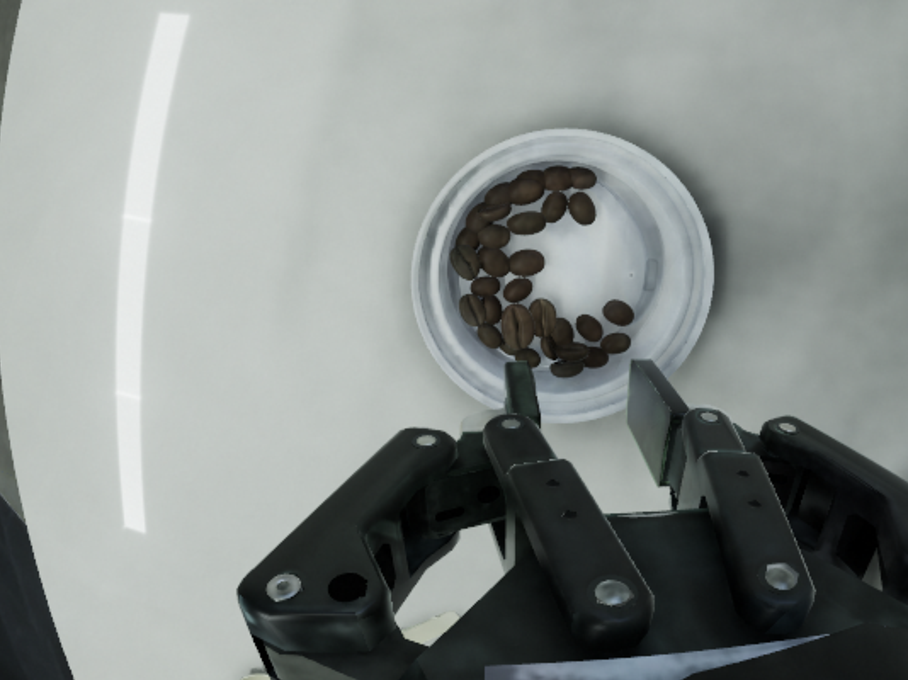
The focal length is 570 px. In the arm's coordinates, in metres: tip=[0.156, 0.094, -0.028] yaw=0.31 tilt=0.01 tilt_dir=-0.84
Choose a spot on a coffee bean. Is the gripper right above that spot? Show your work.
Coffee bean: at (514, 317)
Going straight down, the gripper lands at: (569, 364)
Error right in the image: about -0.018 m
Error up in the image: about 0.017 m
Image right, in the arm's axes = (cos(yaw), sin(yaw)) = (cos(0.31), sin(0.31)) = (0.952, 0.305)
Image up, in the arm's axes = (-sin(yaw), cos(yaw)) = (-0.305, 0.952)
Move = error right * image right + error up * image up = -0.018 * (0.952, 0.305) + 0.017 * (-0.305, 0.952) = (-0.022, 0.011) m
Goal = tip + move = (0.156, 0.094) + (-0.022, 0.011) = (0.134, 0.105) m
Distance to move = sqrt((-0.022)^2 + 0.011^2) = 0.025 m
Lined up (within 0.02 m)? 0.025 >= 0.02, so no
